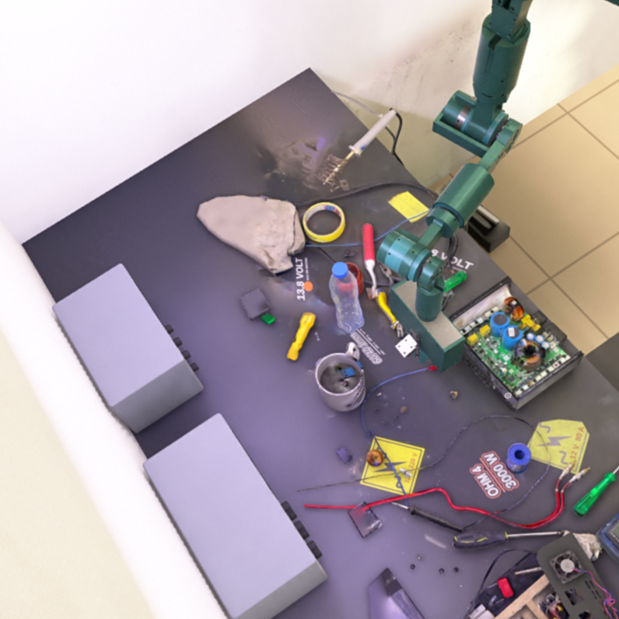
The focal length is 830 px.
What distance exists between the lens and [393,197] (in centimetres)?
178.4

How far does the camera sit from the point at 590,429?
59.03 inches

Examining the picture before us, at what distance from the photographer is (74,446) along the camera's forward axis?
997 millimetres

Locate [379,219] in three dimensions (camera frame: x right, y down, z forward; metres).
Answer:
(0.149, -0.190, 1.764)

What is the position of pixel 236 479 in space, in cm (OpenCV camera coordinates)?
(-12.1, 28.4, 137.9)

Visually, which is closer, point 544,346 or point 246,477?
point 246,477

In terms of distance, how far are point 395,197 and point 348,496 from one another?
2.139ft

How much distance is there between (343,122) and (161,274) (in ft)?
1.77

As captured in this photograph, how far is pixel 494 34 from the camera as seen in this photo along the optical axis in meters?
1.16

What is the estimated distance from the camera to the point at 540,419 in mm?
1520

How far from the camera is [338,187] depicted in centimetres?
181.0

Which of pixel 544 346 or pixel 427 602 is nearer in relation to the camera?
pixel 427 602

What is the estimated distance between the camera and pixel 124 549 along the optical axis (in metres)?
0.90

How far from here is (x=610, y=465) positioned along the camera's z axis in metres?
1.47

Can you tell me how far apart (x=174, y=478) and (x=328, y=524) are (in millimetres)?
295

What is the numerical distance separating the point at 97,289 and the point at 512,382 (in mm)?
808

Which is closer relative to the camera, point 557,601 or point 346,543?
point 557,601
